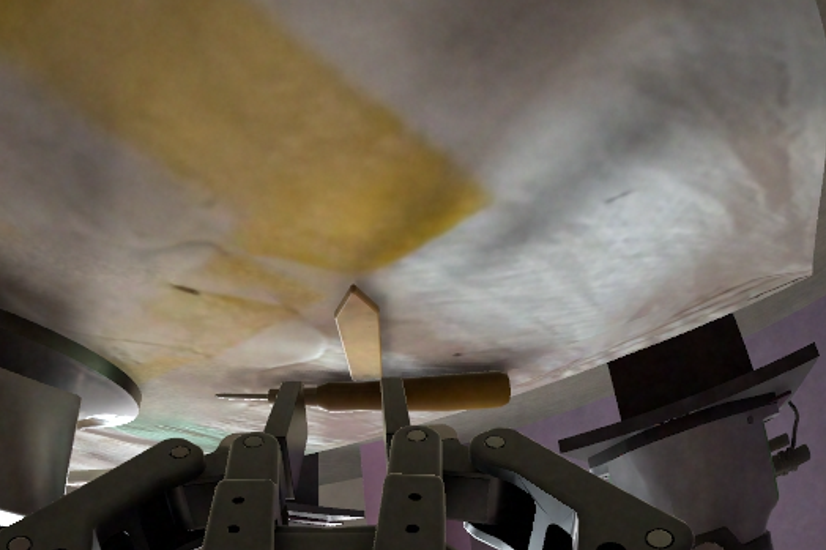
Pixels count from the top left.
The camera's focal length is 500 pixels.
**How far to go forward till I'm level with the yellow handled screwdriver at x=498, y=388 in millimeters?**
42

**Tell me the sideways offset of the yellow handled screwdriver at x=498, y=388 relative to the end effector. Give it in millimeters. Count right as positive.**
65

**In this image, is the spot at x=286, y=328 less than 59 millimetres from the tips of the fingers?**
Yes

**quick check: the spot at x=654, y=300 left or right of the tool tip**
right

**Give me the side offset to the spot at x=719, y=290, measured from the fingertips. Give it in millimeters. Count right as positive.**
151

